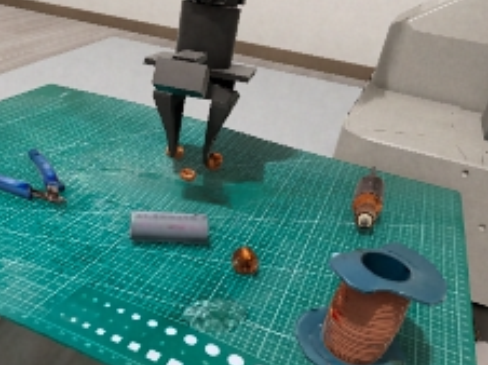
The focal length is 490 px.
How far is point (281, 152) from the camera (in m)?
0.634
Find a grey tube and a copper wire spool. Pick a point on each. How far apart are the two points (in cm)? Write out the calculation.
Grey tube: pixel (188, 234), depth ~ 41.9 cm
Copper wire spool: pixel (333, 333), depth ~ 32.7 cm
Offset in the image plane ~ 11.7 cm
Depth offset = 41.9 - 32.7 = 9.2 cm
Straight-line distance = sqrt(offset in the image plane**2 + depth offset**2) = sqrt(11.7**2 + 9.2**2) = 14.9 cm
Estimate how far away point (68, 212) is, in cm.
45.7
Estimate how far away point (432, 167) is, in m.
0.624
